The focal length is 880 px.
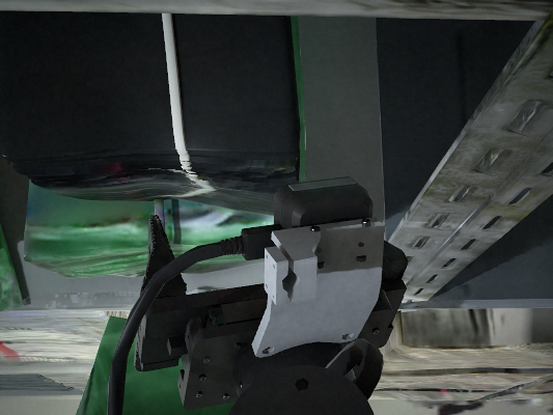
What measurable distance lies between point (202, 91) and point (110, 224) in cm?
14.1

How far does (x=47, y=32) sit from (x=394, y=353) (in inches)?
17.23

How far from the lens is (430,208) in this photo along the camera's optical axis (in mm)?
446

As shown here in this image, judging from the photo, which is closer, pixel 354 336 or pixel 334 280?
pixel 334 280

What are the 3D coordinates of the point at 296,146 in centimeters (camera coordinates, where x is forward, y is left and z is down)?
(52.3, -1.2, -3.6)

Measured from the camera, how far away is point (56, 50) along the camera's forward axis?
53.5 centimetres

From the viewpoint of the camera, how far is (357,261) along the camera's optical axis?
0.388 m

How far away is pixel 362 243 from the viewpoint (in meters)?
0.388

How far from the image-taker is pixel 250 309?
0.413 metres

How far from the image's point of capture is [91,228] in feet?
2.026

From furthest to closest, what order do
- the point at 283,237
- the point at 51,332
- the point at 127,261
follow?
the point at 51,332 → the point at 127,261 → the point at 283,237

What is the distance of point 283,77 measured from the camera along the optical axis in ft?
1.744

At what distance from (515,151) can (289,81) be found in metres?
0.198

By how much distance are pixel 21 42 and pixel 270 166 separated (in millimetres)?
170

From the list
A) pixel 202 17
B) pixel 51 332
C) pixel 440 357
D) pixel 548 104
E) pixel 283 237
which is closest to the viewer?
pixel 548 104

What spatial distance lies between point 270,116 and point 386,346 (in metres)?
0.365

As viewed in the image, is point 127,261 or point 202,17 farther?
point 127,261

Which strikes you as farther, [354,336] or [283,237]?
[354,336]

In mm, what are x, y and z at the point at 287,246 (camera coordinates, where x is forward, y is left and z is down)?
(361, -5, 16)

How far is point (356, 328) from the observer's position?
414mm

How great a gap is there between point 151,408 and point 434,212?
25.7cm

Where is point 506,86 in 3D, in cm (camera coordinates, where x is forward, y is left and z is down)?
(30.0, -7.9, -4.1)

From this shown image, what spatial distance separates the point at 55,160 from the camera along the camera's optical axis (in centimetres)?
53.1
